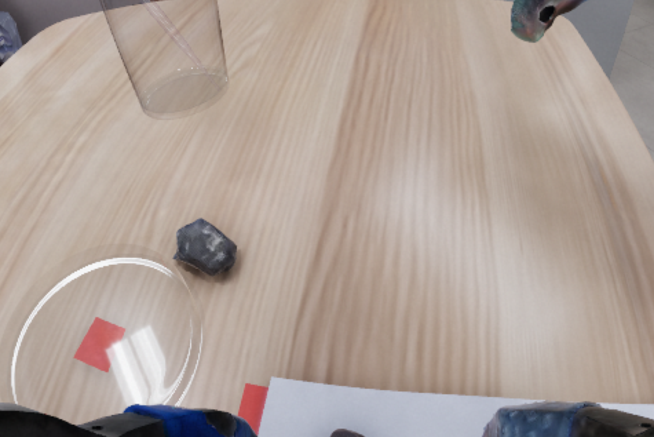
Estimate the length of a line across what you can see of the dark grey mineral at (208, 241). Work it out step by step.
True span ≈ 1.9 cm
Edges: (196, 268), (215, 227)
Span in the image = sqrt((215 - 196)^2 + (268 - 227)^2) = 45 px
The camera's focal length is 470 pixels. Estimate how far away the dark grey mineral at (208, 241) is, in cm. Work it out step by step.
Depth = focal length * true span / span in the image = 470 * 1.9 / 45 = 19.8 cm
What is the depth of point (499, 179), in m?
0.23
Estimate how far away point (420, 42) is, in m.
0.32
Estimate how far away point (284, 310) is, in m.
0.19
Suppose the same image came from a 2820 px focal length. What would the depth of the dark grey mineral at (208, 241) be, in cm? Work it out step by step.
Depth = focal length * true span / span in the image = 2820 * 1.9 / 45 = 119.1 cm
